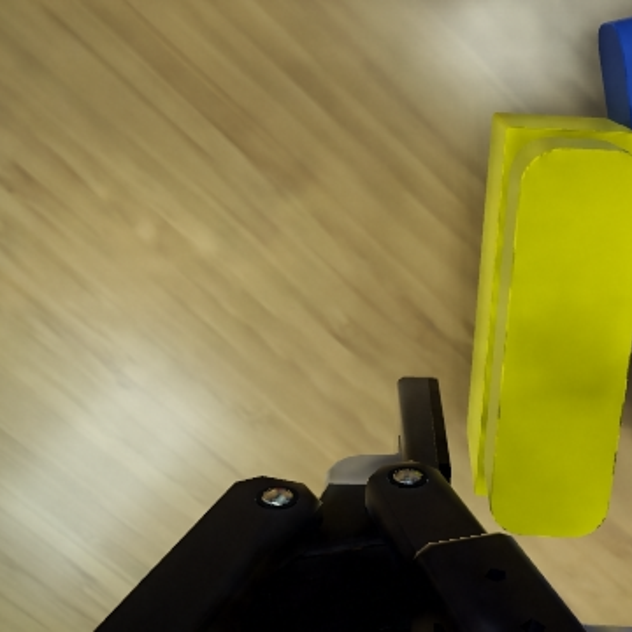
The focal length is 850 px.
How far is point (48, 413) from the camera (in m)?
0.260
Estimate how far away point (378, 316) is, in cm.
24.7
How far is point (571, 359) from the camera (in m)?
0.187
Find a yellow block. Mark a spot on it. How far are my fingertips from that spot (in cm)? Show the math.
Where the fingertips would meet: pixel (549, 426), depth ≈ 16.9 cm
Yellow block: pixel (539, 404), depth ≈ 19.1 cm
Forward = object depth − fingertip depth = 19.1 − 16.9 = 2.2 cm
Right of the fingertips ≈ 0.2 cm
Down from the fingertips ≈ -0.2 cm
Total distance = √(forward² + right² + down²) = √(2.2² + 0.2² + (-0.2)²) = 2.2 cm
